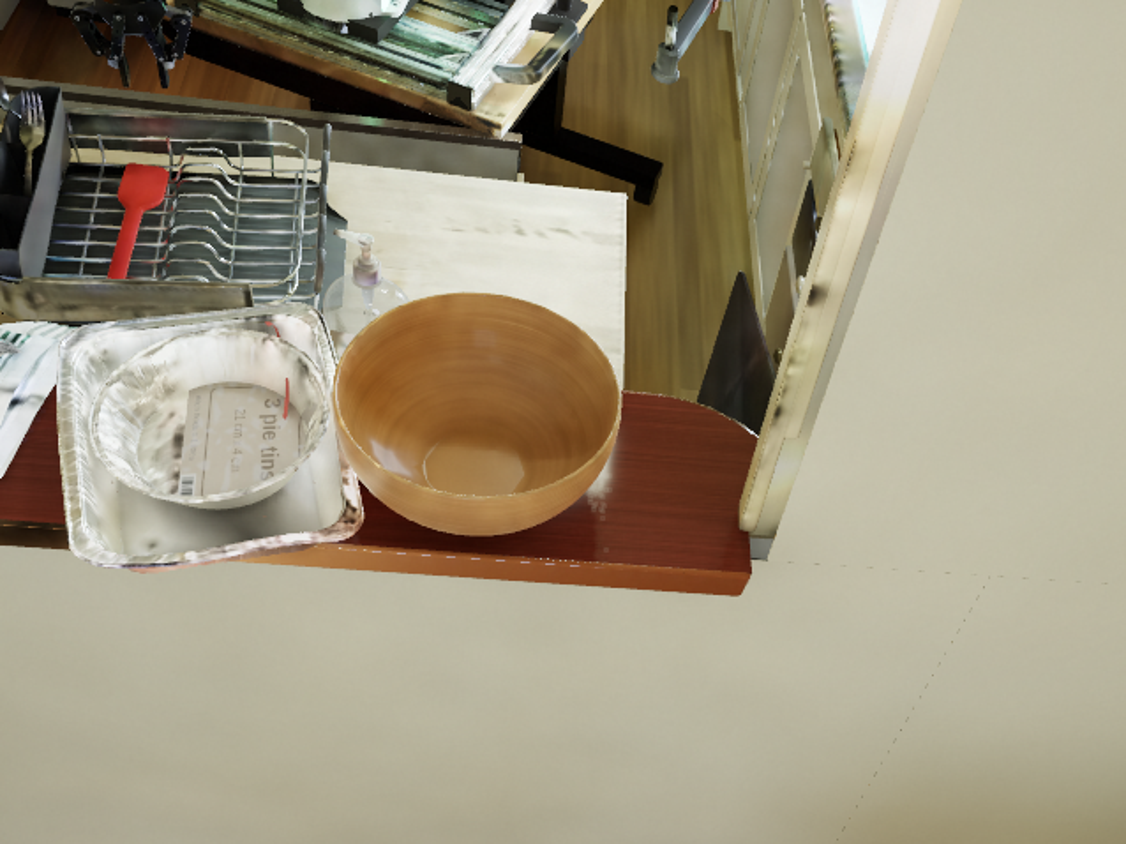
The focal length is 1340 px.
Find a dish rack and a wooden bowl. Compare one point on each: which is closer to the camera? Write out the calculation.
Dish rack: at (240, 142), depth: about 178.9 cm
Wooden bowl: at (479, 401), depth: about 144.3 cm
Compare the depths: 144.3 < 178.9
Closer to the camera: wooden bowl
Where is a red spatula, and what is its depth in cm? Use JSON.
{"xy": [133, 188], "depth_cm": 174.1}
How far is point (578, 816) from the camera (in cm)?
193.9
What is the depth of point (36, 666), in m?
1.580
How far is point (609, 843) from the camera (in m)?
2.014
